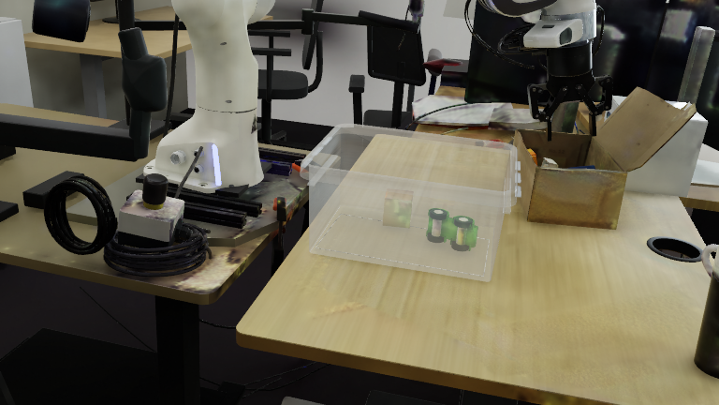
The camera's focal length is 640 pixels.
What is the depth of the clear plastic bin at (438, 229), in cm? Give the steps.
True size ~ 29.6 cm
Edge pixels: (308, 183), (510, 214)
Size in the image = sqrt((510 - 308)**2 + (214 - 183)**2) = 204 px
Distance from the camera = focal length * true size / size in the image = 640 * 29.6 / 204 = 92.9 cm
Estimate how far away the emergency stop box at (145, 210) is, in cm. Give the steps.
True size ~ 9.2 cm
Edge pixels: (119, 210), (183, 210)
Size in the image = 183 - 119 = 64 px
Distance from the camera = focal length * true size / size in the image = 640 * 9.2 / 64 = 92.0 cm
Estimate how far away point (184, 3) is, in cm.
99.9
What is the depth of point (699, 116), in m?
1.310
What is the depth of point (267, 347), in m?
0.806
